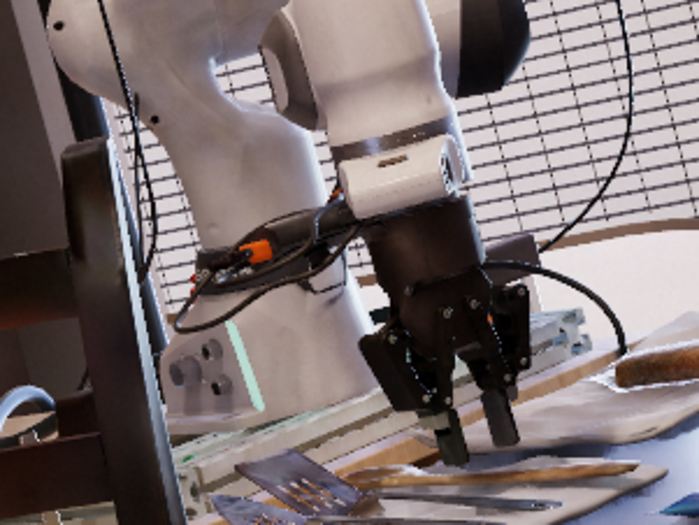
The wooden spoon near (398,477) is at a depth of 9.5 feet.
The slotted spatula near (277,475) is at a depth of 9.5 feet.
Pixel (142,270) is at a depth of 10.7 feet.
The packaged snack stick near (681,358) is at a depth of 10.2 feet.
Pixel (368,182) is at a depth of 9.0 feet.
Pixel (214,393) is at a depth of 11.1 feet.
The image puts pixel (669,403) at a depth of 9.9 feet.
